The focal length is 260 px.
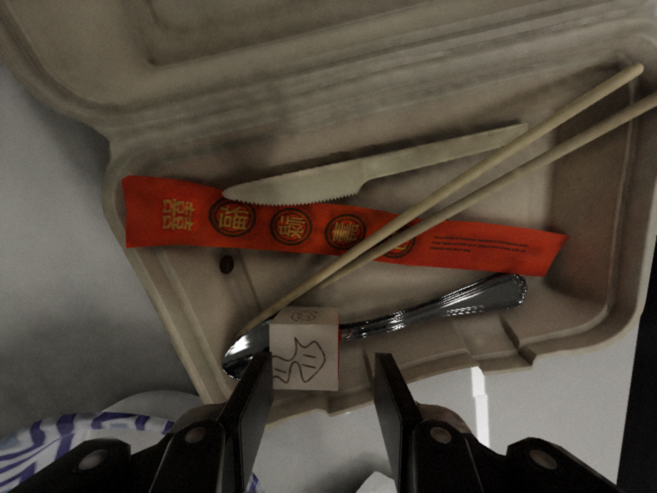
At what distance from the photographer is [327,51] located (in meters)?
0.094

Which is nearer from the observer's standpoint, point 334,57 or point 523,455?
point 523,455

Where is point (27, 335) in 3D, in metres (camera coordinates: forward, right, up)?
(0.154, -0.176, -0.052)

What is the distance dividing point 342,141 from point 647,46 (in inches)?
4.63

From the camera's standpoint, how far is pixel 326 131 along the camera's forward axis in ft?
0.351

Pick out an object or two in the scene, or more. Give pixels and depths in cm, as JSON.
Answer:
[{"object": "plastic knife", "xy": [305, 187], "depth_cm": 12.2}, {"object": "wooden chopstick", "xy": [341, 272], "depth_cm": 13.5}, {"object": "metal spoon", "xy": [486, 293], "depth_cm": 14.9}, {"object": "orange chopstick sleeve", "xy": [158, 217], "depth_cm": 11.0}]

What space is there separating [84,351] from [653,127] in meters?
0.308

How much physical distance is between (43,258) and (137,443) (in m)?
0.133

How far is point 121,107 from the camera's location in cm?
9.4

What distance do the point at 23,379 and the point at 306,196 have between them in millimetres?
209

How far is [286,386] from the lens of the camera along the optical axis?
115 mm

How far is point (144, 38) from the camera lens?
11.8 cm

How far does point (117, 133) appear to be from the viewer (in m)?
0.094

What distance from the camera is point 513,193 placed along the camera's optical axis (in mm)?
142

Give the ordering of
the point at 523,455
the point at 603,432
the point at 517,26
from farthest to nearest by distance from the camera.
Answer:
the point at 603,432 → the point at 517,26 → the point at 523,455

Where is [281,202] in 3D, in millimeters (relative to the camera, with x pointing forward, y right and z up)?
(123, -22, 21)

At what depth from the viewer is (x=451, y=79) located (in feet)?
0.321

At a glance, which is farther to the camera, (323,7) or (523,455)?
(323,7)
